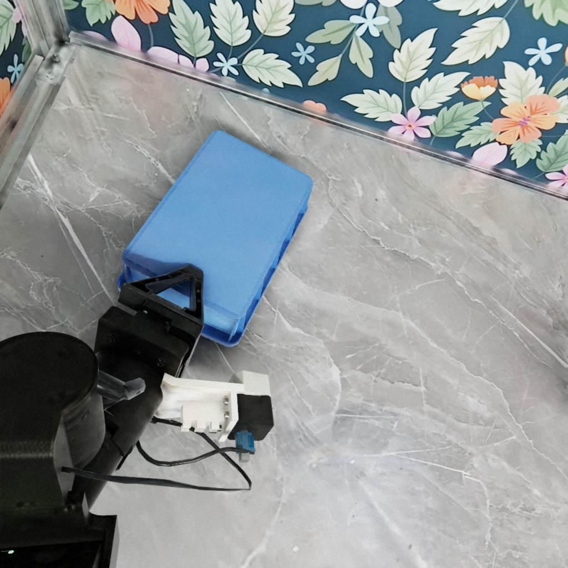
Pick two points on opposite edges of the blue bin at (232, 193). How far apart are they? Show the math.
Actual size ~ 13.7 cm
Edge pixels: (158, 204), (277, 267)
Size in pixels = sqrt((277 - 158)**2 + (267 - 204)**2) = 135 px
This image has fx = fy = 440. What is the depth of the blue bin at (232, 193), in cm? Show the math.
Depth = focal length * actual size / size in pixels = 440 * 13.7 / 135 = 44.7 cm
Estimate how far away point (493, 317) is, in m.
0.54
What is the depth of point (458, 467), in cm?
47.1
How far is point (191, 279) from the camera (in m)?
0.38
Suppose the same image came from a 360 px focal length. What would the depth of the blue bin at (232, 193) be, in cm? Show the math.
Depth = focal length * actual size / size in pixels = 360 * 13.7 / 135 = 36.5 cm
